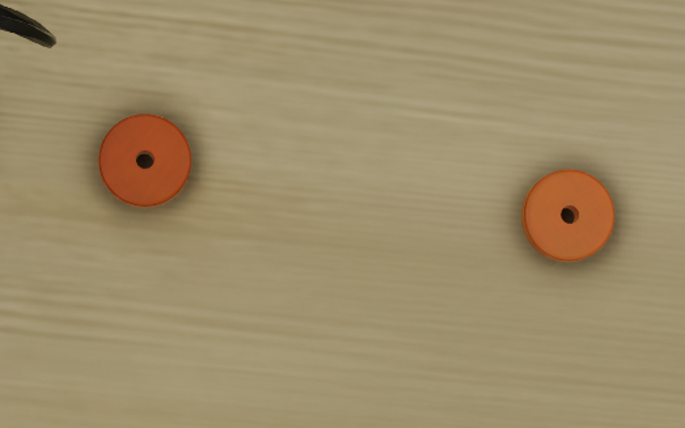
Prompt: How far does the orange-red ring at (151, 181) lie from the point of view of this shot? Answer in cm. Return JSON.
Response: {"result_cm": 122}

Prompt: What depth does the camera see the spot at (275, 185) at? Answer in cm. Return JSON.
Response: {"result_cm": 124}

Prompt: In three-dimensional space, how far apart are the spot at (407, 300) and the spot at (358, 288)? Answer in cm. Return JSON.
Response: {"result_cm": 2}

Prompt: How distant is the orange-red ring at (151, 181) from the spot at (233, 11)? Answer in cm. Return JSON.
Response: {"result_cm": 8}

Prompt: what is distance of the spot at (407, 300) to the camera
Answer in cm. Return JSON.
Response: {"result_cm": 124}

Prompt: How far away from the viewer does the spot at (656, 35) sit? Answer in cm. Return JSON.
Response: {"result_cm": 126}

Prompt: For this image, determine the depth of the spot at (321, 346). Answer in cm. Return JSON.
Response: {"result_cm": 123}

